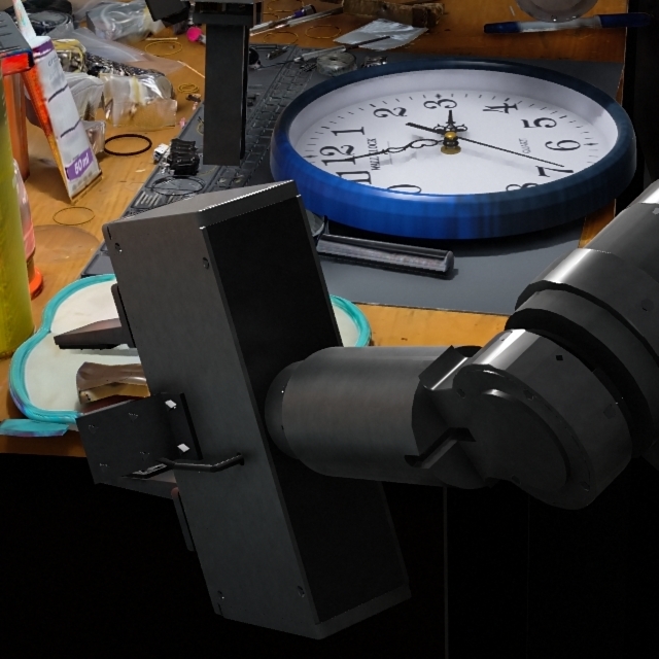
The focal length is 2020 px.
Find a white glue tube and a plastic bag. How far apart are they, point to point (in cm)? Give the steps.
White glue tube: pixel (51, 84), depth ≈ 139.2 cm
Plastic bag: pixel (134, 95), depth ≈ 151.2 cm
Gap in the image plane ≈ 4.6 cm
Depth gap = 151.2 − 139.2 = 12.0 cm
Total distance = √(gap in the image plane² + depth gap²) = √(4.6² + 12.0²) = 12.9 cm
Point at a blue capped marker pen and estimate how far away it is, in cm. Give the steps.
Location: (592, 23)
Edges: (483, 28), (650, 18)
Apparent size = √((650 − 483)² + (28 − 18)²) = 167 px
Real size ≈ 13.9 cm
Depth = focal length × real size ÷ apparent size = 2020 × 13.9 ÷ 167 = 168.1 cm
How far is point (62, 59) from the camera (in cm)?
156.7
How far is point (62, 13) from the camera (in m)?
1.70
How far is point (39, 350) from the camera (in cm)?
120.3
